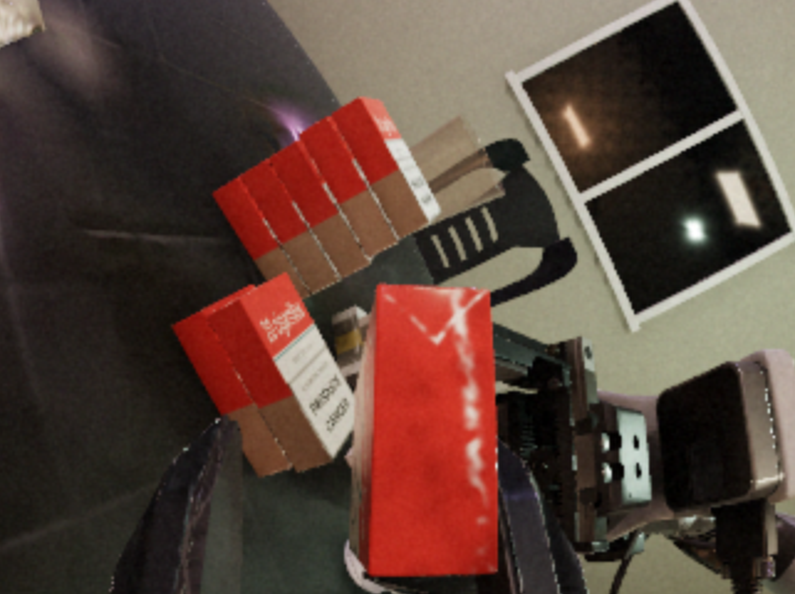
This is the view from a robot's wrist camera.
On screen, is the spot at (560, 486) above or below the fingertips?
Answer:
below
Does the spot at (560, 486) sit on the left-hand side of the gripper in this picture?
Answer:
no
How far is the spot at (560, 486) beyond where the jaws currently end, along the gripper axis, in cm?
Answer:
roughly 1.5 centimeters
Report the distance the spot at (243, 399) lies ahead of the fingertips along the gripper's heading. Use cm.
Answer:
roughly 10.2 centimeters
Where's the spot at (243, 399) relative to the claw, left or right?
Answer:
left
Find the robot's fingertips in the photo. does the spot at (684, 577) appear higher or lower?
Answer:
lower
